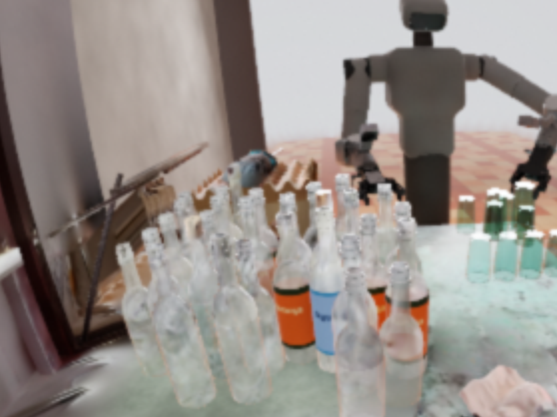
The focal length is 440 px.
What is the true 3D distance from the glass bottle at [352, 362] to the pink rag at [488, 396]? Roughly is fine.
Answer:
Approximately 10 in
How far does the camera sit from the pink rag at [488, 396]? Roughly is fine.
Answer:
Approximately 23 in
From the spot at pixel [148, 204], how far is the spot at pixel [506, 70]? Roughly is fine.
Answer:
Approximately 47 in
